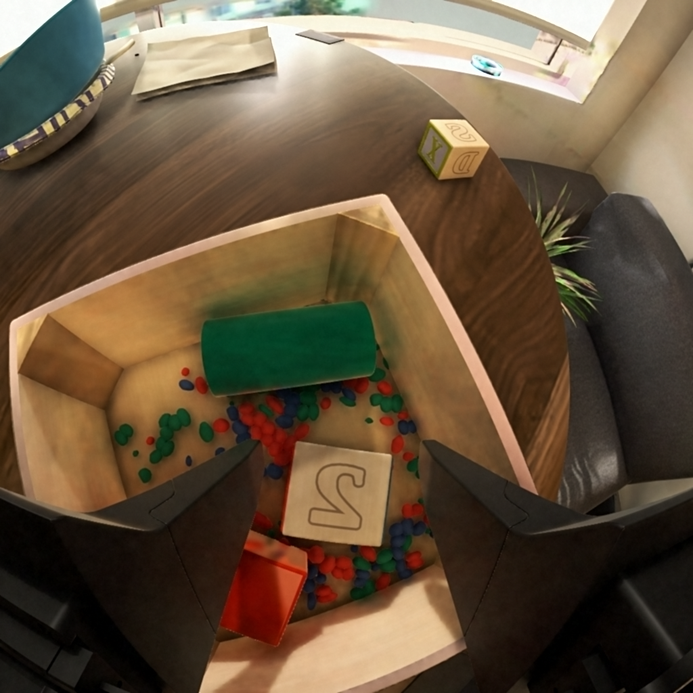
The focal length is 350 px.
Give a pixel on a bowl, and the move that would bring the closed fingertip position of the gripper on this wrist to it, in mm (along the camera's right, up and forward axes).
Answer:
(60, 140), offset (-216, 190, 65)

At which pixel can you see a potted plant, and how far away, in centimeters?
(571, 274), 78.0 centimeters

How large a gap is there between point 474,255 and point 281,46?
0.298m

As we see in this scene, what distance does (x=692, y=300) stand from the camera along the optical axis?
24.78 inches

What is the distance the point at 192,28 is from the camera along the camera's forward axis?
271 mm

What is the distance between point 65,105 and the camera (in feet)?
0.474

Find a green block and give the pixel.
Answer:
(260,350)

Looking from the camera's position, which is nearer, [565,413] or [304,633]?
[304,633]

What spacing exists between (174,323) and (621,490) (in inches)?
72.99

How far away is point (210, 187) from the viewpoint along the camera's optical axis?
174mm

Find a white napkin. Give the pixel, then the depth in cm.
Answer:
(173,71), 21.3 cm

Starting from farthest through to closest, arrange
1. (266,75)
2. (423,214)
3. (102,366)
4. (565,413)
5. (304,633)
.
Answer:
(266,75) → (423,214) → (565,413) → (102,366) → (304,633)

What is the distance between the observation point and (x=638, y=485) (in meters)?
1.066

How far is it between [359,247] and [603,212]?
1.119 m

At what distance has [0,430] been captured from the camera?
0.111 meters

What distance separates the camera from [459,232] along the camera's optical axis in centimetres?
18.3

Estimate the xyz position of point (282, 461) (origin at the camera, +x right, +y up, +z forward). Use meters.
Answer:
(-0.024, -0.043, 0.122)

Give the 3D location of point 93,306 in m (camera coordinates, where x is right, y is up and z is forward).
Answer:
(-0.077, 0.012, 0.085)

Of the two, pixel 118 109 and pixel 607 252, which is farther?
pixel 607 252

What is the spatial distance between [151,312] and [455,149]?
0.177 metres

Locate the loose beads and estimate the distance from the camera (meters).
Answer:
(399, 538), 0.117 meters

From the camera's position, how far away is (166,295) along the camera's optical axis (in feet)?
0.323
